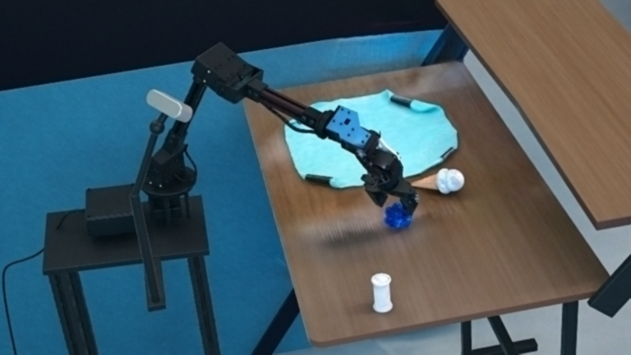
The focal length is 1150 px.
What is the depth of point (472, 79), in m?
2.33
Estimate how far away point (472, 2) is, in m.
2.34
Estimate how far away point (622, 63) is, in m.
2.07
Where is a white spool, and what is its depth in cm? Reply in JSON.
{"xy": [380, 282], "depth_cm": 172.3}
